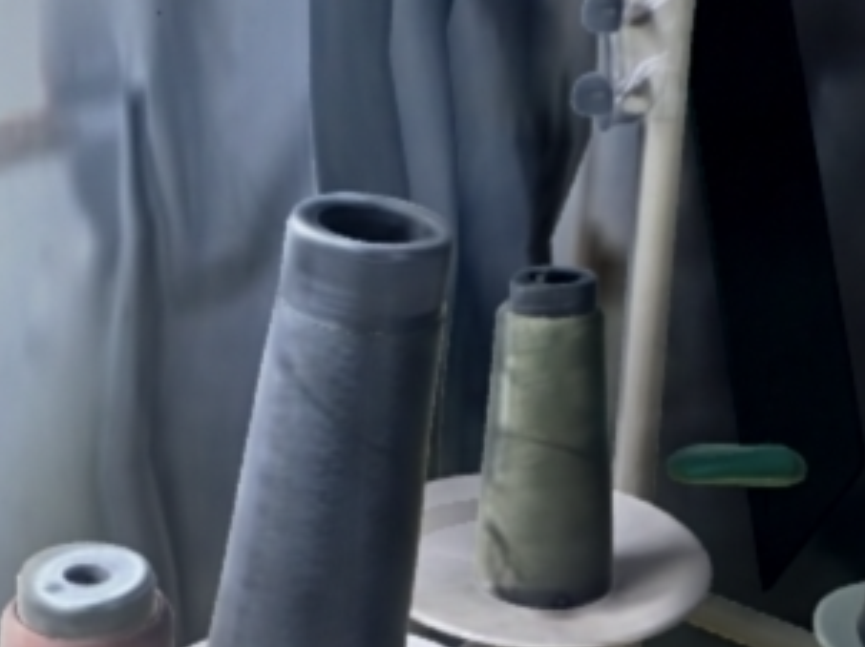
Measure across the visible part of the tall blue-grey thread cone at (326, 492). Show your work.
True size ≈ 5.2 cm
Edges: (240, 478), (423, 508)
Size in pixels = √((423 − 240)² + (508 − 478)²) = 185 px
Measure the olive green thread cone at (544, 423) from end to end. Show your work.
True size ≈ 11.6 cm
Edges: (544, 266), (544, 609)
Size in pixels = 609 − 266 = 343 px
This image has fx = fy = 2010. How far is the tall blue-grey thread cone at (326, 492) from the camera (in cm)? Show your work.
Depth = focal length × true size / size in pixels = 2010 × 5.2 / 185 = 56.5 cm
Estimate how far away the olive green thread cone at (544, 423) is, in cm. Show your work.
Depth = focal length × true size / size in pixels = 2010 × 11.6 / 343 = 68.0 cm
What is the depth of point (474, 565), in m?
0.710
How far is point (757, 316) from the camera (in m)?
1.152
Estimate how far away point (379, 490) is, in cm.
55.0
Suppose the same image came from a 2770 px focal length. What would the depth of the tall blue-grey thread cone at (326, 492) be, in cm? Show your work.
Depth = focal length × true size / size in pixels = 2770 × 5.2 / 185 = 77.9 cm
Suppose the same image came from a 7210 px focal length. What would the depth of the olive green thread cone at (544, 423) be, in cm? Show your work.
Depth = focal length × true size / size in pixels = 7210 × 11.6 / 343 = 243.8 cm
